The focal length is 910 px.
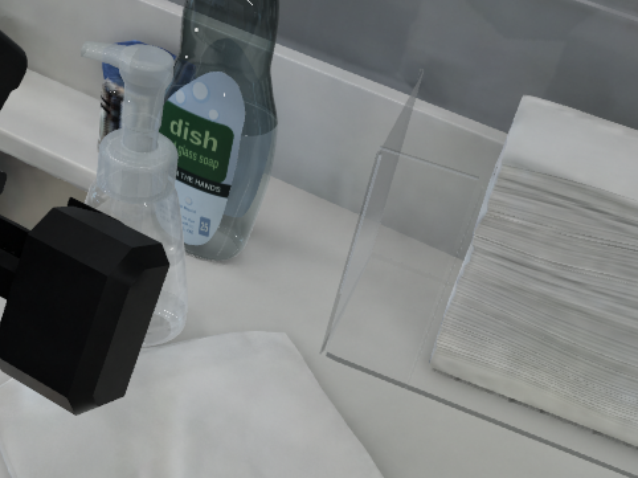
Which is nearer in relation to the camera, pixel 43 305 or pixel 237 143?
pixel 43 305

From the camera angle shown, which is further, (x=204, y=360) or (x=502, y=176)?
(x=204, y=360)

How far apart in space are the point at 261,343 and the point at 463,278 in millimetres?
130

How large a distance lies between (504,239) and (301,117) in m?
0.226

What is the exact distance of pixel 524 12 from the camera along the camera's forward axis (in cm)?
58.5

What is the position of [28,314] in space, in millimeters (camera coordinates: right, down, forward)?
(-95, 25, 296)

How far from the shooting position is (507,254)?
51.4 cm

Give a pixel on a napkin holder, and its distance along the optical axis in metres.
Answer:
[428,193], 0.486 metres

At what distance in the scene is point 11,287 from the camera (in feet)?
0.977

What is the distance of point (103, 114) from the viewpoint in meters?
0.677

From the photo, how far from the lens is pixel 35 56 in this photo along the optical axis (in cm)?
76.8

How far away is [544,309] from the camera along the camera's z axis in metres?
0.530

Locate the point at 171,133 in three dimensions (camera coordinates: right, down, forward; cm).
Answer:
(-9.3, -6.7, 57.5)

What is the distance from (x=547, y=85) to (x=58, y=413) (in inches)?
14.40

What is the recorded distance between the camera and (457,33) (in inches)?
24.05

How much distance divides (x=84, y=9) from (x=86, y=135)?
0.102 meters

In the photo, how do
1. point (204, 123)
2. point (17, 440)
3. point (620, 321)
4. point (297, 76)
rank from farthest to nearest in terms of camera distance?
point (297, 76)
point (204, 123)
point (620, 321)
point (17, 440)

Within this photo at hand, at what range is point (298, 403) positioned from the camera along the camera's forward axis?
0.531 metres
